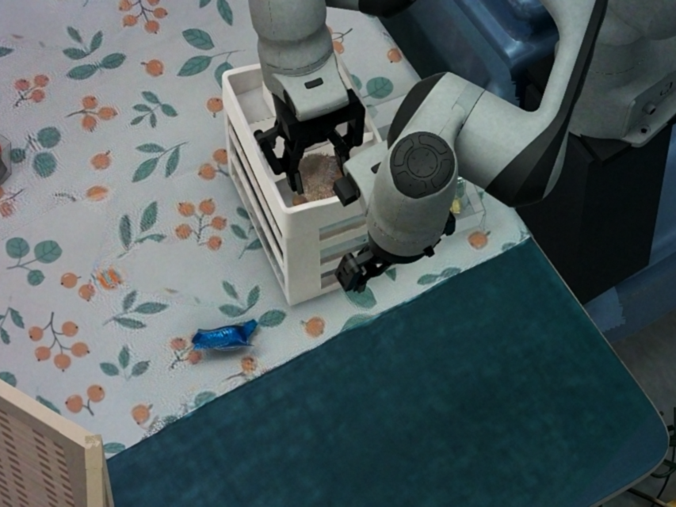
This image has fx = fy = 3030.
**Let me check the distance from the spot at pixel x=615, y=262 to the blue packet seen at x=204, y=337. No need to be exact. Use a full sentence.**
A straight line from the spot at pixel x=615, y=262 to the blue packet seen at x=204, y=337 would be 75 cm long.

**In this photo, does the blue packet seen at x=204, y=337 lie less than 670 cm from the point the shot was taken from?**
yes

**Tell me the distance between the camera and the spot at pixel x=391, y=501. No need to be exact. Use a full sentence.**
As far as I can tell, the spot at pixel x=391, y=501 is 372 cm from the camera.

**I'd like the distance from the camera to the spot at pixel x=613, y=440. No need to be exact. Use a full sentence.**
From the viewpoint of this photo, the spot at pixel x=613, y=440 is 375 cm away.

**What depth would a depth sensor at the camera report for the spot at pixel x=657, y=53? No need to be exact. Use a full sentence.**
From where the picture was taken, the spot at pixel x=657, y=53 is about 388 cm away.

